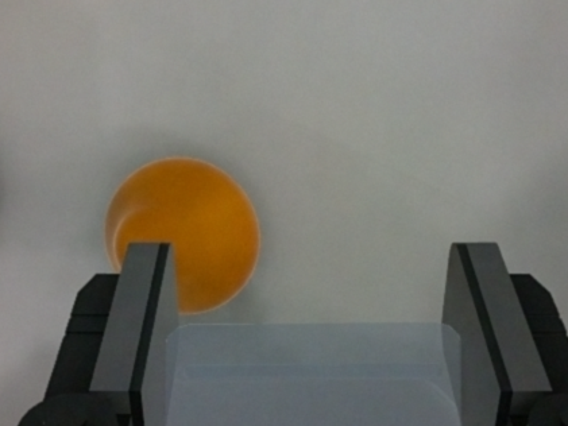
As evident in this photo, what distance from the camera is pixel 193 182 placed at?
397mm

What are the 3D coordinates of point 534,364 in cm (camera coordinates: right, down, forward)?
(3.3, 2.0, 12.3)

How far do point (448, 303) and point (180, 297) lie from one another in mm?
252

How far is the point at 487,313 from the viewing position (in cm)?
13.2

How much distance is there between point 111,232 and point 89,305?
0.260m

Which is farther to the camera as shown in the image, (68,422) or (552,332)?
(552,332)

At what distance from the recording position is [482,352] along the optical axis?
0.129m

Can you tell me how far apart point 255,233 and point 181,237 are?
0.049m

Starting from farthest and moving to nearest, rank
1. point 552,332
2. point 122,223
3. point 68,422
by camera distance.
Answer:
point 122,223, point 552,332, point 68,422

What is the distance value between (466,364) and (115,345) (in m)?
0.052

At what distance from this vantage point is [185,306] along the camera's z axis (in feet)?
1.328

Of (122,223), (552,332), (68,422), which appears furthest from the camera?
(122,223)

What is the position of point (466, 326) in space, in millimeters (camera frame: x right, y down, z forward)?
(27, 17, 140)

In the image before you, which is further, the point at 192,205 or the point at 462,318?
the point at 192,205

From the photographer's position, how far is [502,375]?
4.77 inches

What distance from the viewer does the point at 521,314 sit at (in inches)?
5.19

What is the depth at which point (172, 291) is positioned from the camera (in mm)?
150

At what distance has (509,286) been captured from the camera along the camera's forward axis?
0.451ft

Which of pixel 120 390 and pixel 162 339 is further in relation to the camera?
pixel 162 339

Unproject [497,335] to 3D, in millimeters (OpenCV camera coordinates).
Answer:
(29, 17, 128)

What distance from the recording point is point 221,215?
1.299 feet
